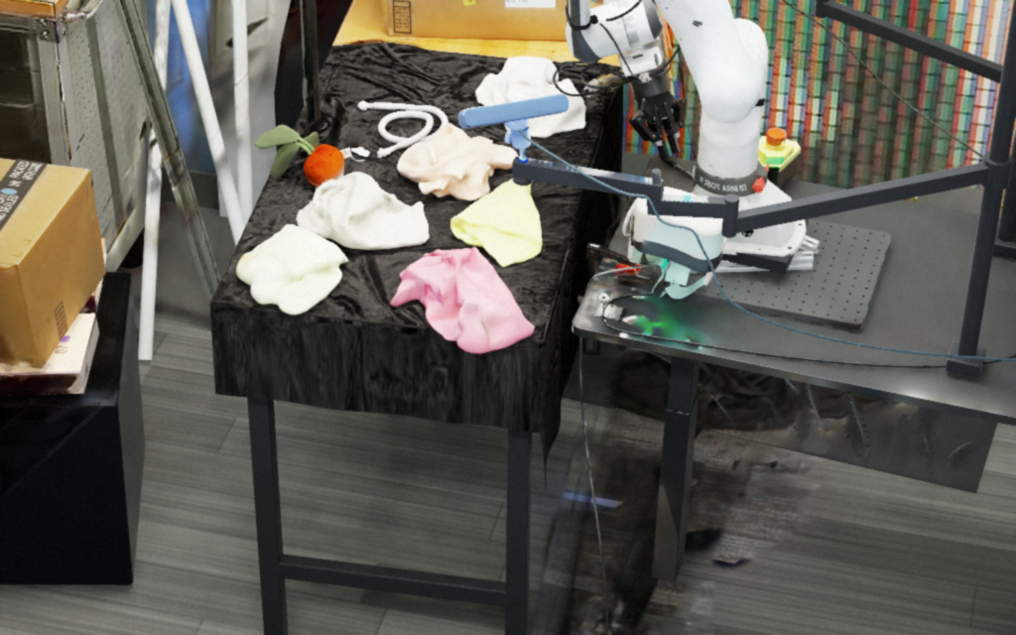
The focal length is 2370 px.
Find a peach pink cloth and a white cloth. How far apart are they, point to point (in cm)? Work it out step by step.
Peach pink cloth: pixel (460, 160), depth ≈ 443.8 cm
White cloth: pixel (339, 213), depth ≈ 430.3 cm
Offset across the image ≈ 24.2 cm
Depth offset = 443.8 − 430.3 = 13.5 cm
Distance = √(offset across the image² + depth offset²) = √(24.2² + 13.5²) = 27.7 cm
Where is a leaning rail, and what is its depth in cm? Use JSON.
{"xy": [201, 261], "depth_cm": 545.8}
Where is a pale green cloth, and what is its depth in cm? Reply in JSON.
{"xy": [286, 273], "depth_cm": 418.1}
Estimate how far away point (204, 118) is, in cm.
535.6
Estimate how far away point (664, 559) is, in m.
4.883
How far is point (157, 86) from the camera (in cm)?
515.3
